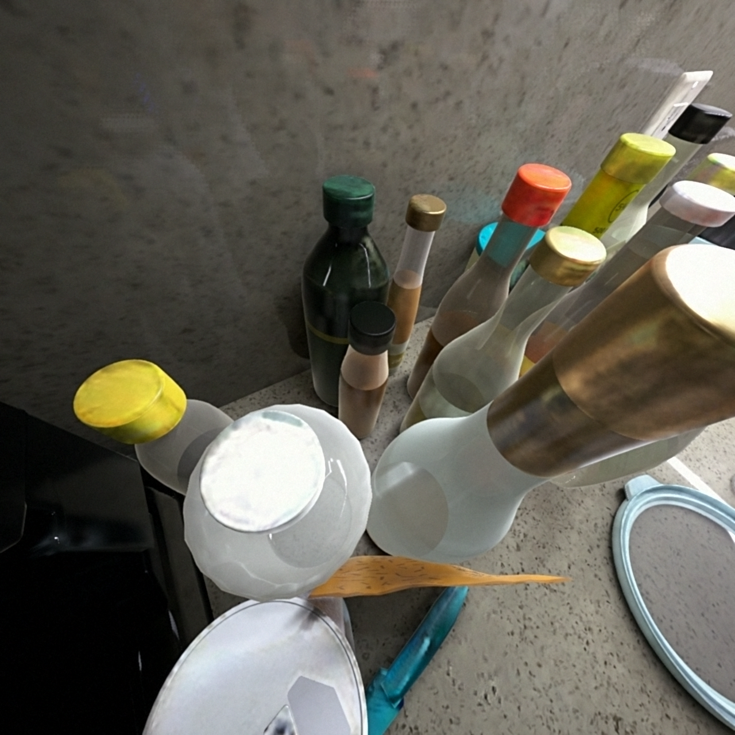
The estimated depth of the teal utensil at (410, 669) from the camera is 21.1 cm.
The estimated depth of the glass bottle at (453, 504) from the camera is 11.9 cm.
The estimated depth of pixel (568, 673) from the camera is 22.7 cm.
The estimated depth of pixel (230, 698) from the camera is 11.3 cm.
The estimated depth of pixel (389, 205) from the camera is 23.4 cm.
